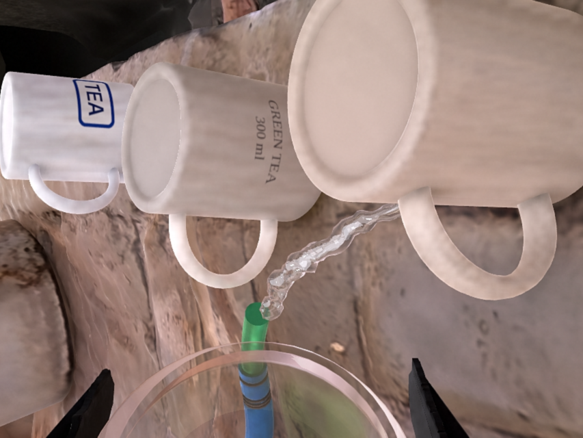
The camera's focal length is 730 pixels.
For point 229,137 and point 431,116, whose distance to the camera is larger? Tell me briefly.

Comparing point 229,137 with point 431,116, the object at greater depth is point 229,137.

Give me the range from the camera to point 4,256. Tell me briefly.

Along the camera's viewing axis, point 4,256 is 93.2 centimeters out.

How far is the white mug at 463,107 from where the picture was taken? Tell me briefly.

The camera is separated from the white mug at 463,107 by 22.7 centimeters.

Report the depth difference of point 234,116 with respect to point 508,148. Tell me briefly.

Subtracting the depth of point 508,148 from that of point 234,116 gives 13.9 centimeters.

So how far away from us is point 376,56 in this picture? Tell me briefly.

From where the picture was taken, point 376,56 is about 24.4 centimeters away.

What distance is point 362,152 from the camera at? Tell me briefly.

Looking through the camera, point 362,152 is about 24.9 centimeters away.

How far does the white mug at 463,107 sit from point 362,152? Tell me briefly.

The segment joining point 362,152 and the white mug at 463,107 has a length of 3.8 centimeters.

